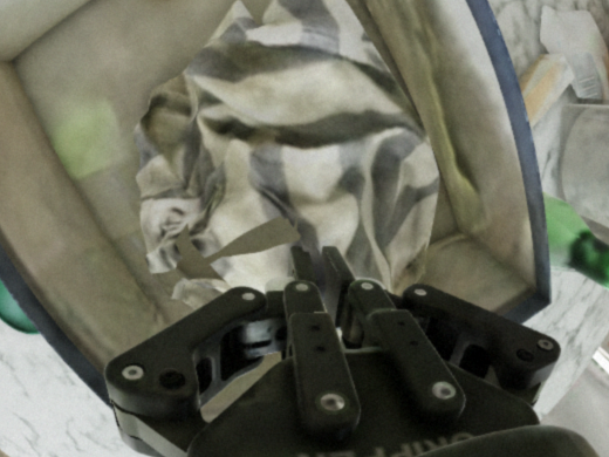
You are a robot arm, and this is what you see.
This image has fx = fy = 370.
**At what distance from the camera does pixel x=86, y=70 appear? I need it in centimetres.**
Looks like 21.8 centimetres.

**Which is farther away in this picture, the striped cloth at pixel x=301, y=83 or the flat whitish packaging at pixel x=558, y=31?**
The flat whitish packaging, by depth.

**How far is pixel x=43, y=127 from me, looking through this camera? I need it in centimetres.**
That's 22.6 centimetres.

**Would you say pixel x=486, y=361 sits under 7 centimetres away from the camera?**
nope

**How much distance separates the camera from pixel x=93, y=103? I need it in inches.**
It's about 9.0 inches away.

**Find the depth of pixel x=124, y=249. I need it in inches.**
About 10.6 inches from the camera.

